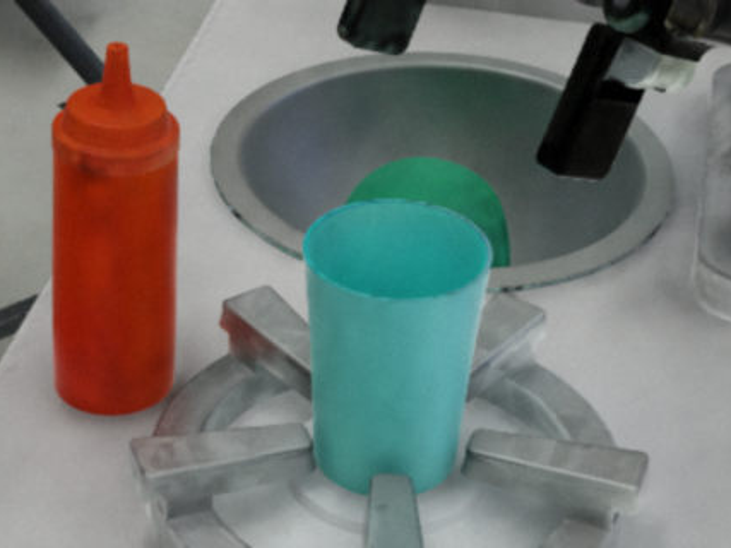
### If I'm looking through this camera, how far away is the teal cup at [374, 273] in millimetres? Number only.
539

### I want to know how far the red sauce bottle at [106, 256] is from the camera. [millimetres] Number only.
546

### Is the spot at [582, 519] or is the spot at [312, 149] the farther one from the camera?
spot at [312, 149]

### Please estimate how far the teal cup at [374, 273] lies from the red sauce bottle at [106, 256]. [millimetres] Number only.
74

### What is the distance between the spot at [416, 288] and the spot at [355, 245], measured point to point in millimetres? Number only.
22

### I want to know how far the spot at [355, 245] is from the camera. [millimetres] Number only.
533

